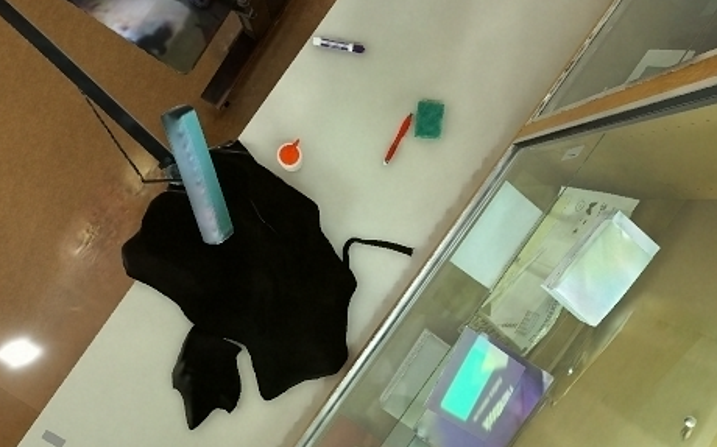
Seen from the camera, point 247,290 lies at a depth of 1.4 m.
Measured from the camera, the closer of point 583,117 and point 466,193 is point 583,117.
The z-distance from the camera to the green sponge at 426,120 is 1.5 m.
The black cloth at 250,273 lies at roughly 1.4 m from the camera.
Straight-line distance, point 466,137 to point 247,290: 0.6 m.
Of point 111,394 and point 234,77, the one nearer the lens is point 111,394.
